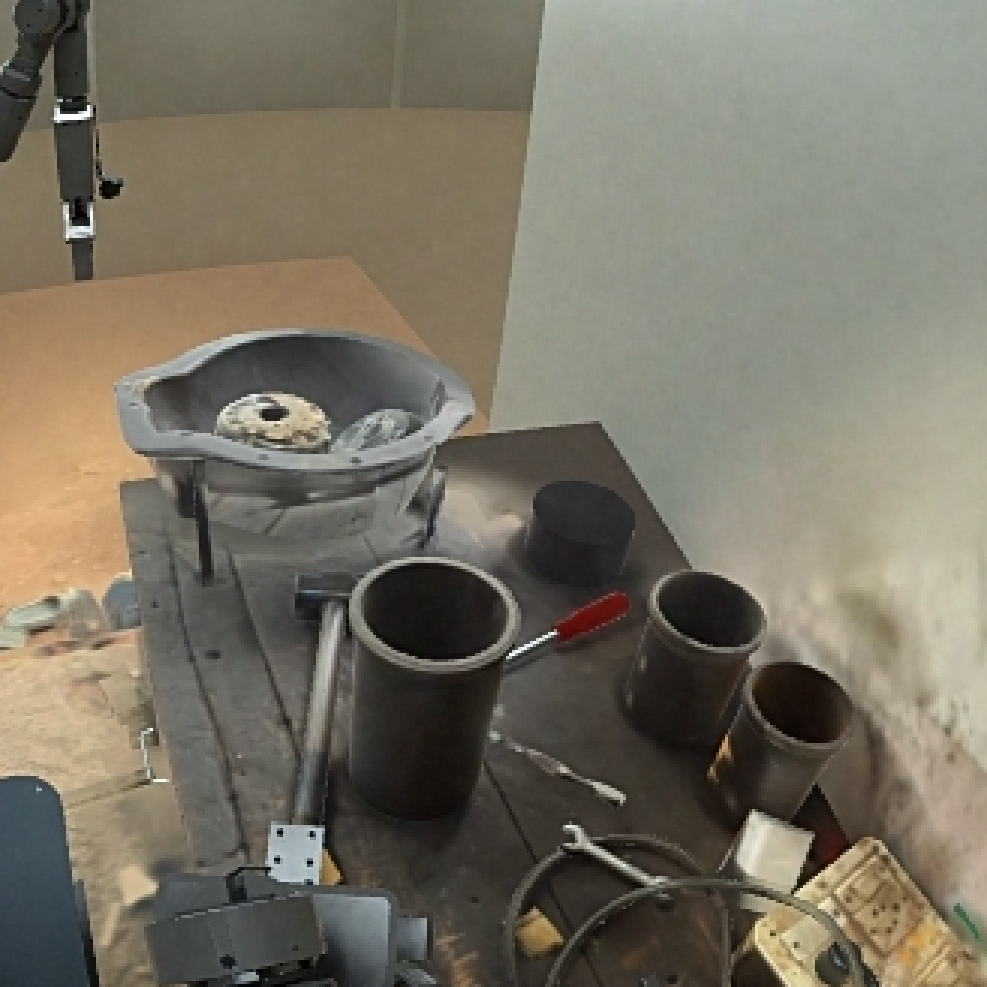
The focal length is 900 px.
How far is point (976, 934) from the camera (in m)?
0.539
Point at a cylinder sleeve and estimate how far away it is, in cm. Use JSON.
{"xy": [443, 687], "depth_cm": 61.1}
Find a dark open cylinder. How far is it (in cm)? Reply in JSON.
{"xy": [807, 711], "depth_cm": 72.6}
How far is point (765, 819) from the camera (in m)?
0.674
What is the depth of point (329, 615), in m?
0.848
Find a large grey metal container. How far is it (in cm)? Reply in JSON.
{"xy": [365, 498], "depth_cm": 84.7}
